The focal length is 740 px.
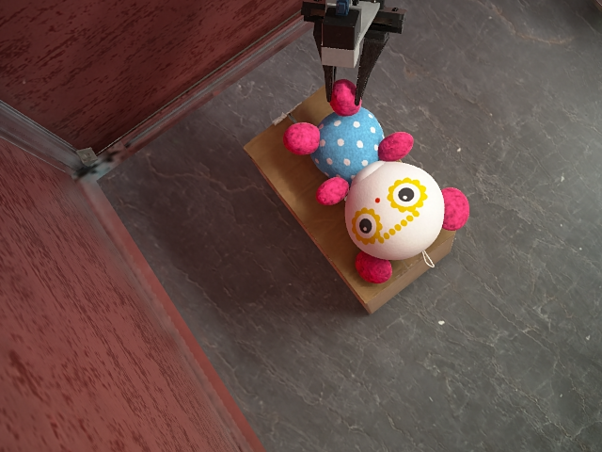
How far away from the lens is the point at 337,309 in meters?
0.988

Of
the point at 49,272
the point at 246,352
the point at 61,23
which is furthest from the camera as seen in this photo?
the point at 246,352

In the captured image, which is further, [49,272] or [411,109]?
[411,109]

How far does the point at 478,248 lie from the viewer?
97.5 centimetres

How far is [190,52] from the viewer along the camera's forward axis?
1.065 m

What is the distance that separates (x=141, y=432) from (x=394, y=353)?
0.385 metres

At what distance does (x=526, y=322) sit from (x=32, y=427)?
0.643 m

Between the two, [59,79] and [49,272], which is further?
[59,79]

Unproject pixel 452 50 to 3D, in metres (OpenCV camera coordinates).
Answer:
(0.210, -0.243, 1.029)

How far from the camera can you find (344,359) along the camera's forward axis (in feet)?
3.197

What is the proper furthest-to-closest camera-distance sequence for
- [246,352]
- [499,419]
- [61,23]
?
[246,352], [499,419], [61,23]

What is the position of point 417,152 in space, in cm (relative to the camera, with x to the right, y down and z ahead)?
(15.8, -10.0, 101.0)

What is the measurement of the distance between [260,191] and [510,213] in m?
0.338

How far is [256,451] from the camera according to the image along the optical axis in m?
0.986

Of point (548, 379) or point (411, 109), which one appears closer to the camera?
point (548, 379)

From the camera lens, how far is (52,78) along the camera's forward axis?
92.5 cm

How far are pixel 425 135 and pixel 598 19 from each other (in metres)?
0.281

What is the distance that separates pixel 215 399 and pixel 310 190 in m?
0.339

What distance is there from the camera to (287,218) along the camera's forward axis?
3.346 feet

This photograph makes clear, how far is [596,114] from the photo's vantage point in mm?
985

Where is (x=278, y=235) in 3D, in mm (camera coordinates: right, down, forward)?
(-30, 14, 1017)

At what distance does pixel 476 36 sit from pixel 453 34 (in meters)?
0.031

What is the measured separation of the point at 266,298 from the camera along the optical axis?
3.294ft
